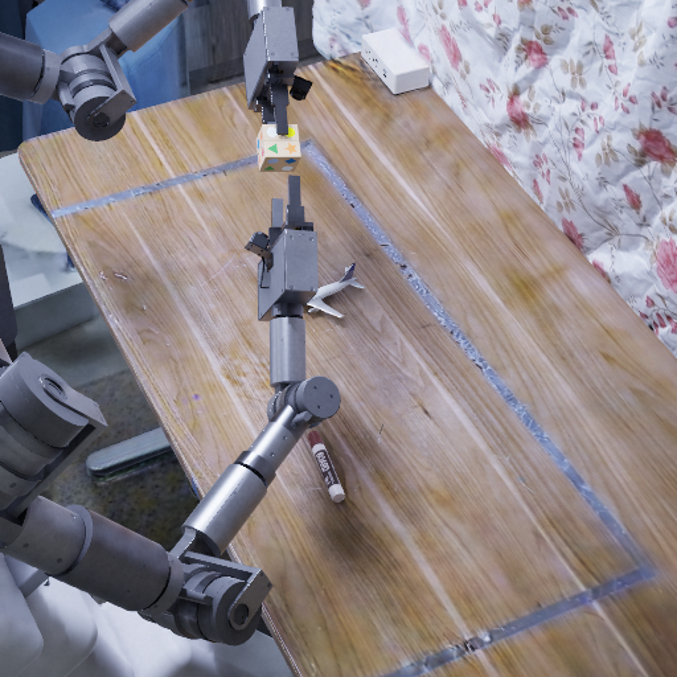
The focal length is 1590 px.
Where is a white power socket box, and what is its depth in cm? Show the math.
Position in the image: (396, 74)
Opposite edges: (376, 76), (412, 46)
Size in pixels = √((412 − 376)² + (76 − 46)²) = 47 px
Real size ≈ 8.4 cm
Depth = focal length × real size ÷ size in pixels = 1590 × 8.4 ÷ 47 = 284.2 cm
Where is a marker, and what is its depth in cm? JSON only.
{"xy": [332, 481], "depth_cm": 218.2}
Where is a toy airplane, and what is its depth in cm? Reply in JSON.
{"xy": [327, 291], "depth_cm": 245.7}
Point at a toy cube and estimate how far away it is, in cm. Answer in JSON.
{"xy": [278, 155], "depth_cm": 216.7}
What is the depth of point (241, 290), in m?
2.490
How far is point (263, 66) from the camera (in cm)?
217.8
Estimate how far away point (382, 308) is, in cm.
246.0
